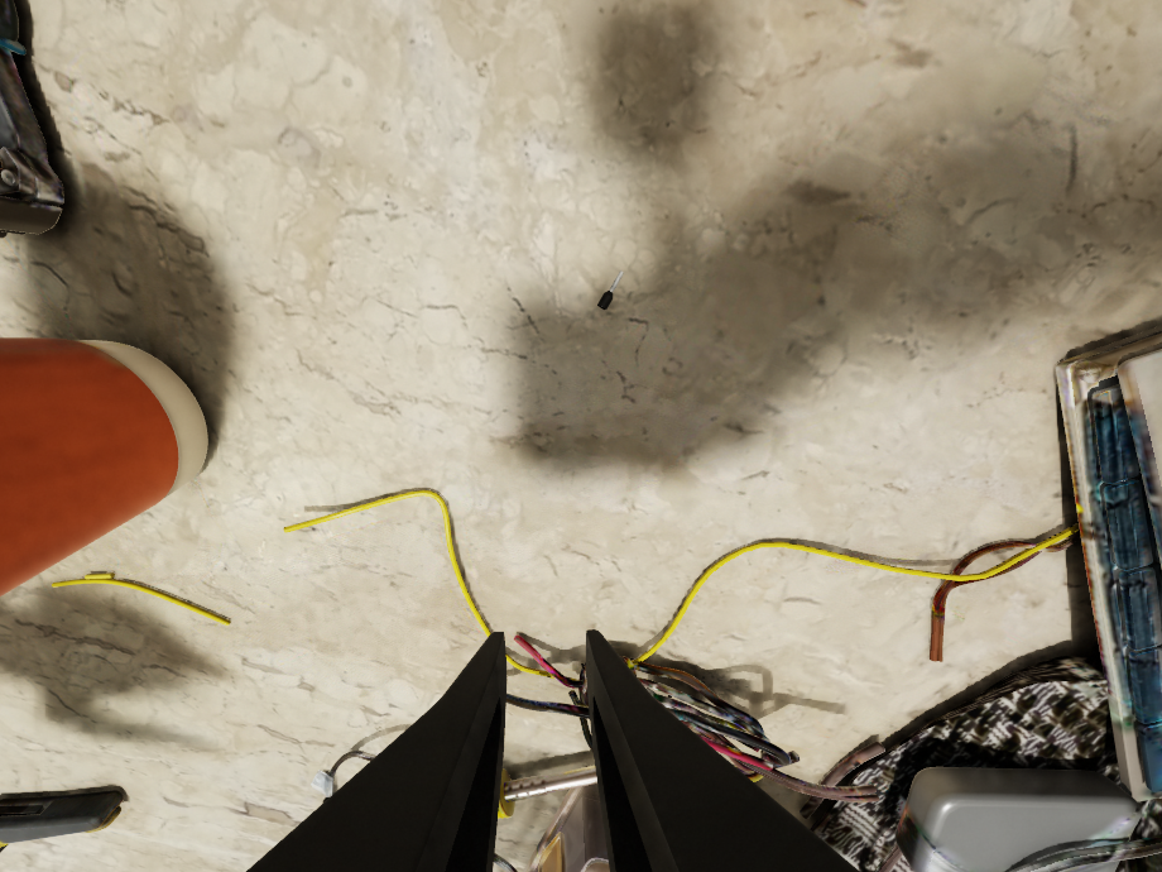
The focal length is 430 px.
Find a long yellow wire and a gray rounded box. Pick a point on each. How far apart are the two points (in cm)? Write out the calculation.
Long yellow wire: pixel (863, 561), depth ≈ 19.5 cm
Gray rounded box: pixel (989, 819), depth ≈ 20.5 cm
Difference in the image plane ≈ 14.3 cm
Depth difference = 20.5 - 19.5 = 1.0 cm
Straight-line distance = sqrt(difference in the image plane^2 + depth difference^2) = sqrt(14.3^2 + 1.0^2) = 14.3 cm
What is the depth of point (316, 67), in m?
0.144
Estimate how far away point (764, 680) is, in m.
0.230
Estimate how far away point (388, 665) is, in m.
0.236
